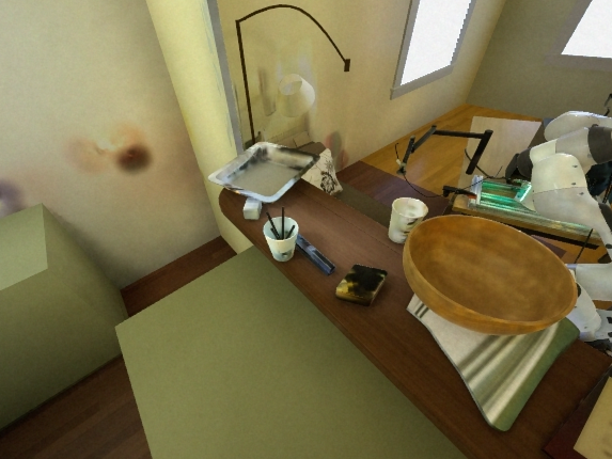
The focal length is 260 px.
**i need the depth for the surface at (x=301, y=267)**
Seen from the camera, the surface at (x=301, y=267) lies at a depth of 28.8 inches.

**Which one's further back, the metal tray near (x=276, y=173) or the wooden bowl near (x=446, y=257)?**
Of the metal tray near (x=276, y=173) and the wooden bowl near (x=446, y=257), the camera is farther from the metal tray.

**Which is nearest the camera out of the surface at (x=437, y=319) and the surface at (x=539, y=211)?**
Looking at the surface at (x=437, y=319) and the surface at (x=539, y=211), the camera sits closer to the surface at (x=437, y=319).

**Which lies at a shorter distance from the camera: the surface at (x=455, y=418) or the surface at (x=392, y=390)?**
Comparing the surface at (x=455, y=418) with the surface at (x=392, y=390), the nearer to the camera is the surface at (x=455, y=418).

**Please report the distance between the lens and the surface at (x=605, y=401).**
From where the picture was taken, the surface at (x=605, y=401) is about 21.0 inches away.

